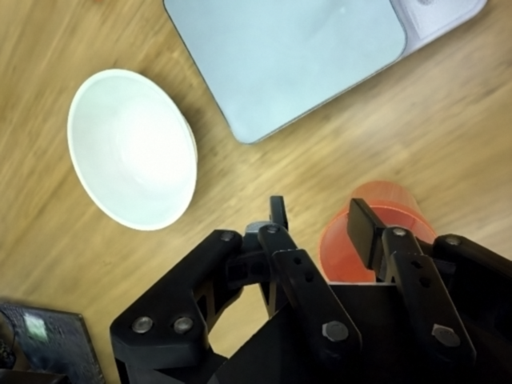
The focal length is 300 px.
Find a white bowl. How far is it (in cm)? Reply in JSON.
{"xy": [148, 142], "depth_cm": 33.5}
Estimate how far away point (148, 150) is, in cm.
33.8
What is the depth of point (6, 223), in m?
0.50
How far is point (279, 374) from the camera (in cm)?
6.7
